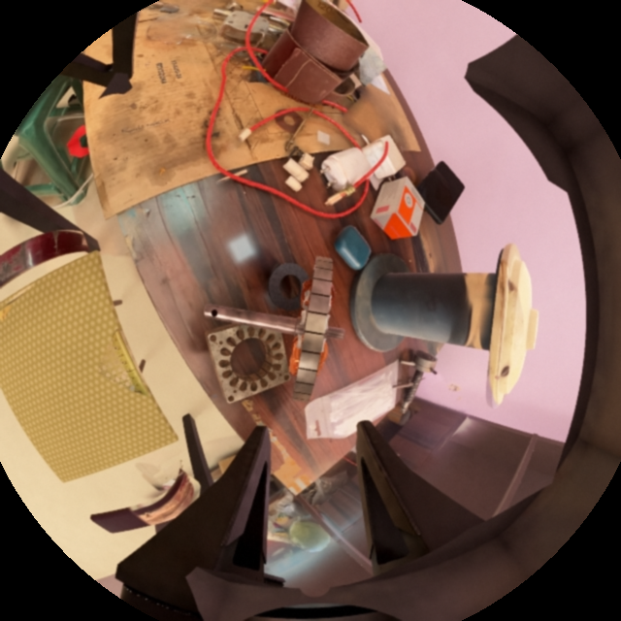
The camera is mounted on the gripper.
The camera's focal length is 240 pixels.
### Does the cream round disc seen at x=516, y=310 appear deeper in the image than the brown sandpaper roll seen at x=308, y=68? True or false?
False

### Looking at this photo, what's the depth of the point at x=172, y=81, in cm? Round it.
15

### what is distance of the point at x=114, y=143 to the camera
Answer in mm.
134

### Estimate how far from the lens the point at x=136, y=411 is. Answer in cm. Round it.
40

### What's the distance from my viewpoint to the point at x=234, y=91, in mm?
190

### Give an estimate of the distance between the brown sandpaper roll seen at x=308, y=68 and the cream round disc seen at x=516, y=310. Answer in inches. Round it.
13

